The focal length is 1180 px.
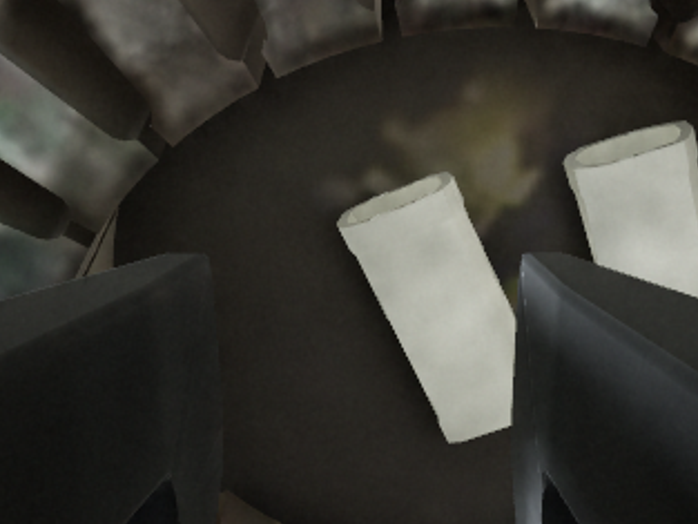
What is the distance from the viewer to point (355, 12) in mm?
88

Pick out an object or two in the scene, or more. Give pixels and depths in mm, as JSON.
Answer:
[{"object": "white sleeve", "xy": [469, 340], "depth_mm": 128}]

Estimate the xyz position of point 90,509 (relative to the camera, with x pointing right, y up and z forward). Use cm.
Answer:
(-1.0, -0.9, 4.6)

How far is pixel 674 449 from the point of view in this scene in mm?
35

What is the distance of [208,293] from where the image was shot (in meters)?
0.069

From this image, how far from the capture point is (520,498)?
69mm

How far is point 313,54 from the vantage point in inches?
3.51

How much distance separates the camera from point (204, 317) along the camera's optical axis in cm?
6.8

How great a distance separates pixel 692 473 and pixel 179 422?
1.30 inches

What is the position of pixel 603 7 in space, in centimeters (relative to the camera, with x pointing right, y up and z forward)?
(1.9, 1.9, 8.7)

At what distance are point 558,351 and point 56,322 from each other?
2.2cm

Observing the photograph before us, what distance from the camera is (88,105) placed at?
94 millimetres

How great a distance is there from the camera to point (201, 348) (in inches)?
2.65
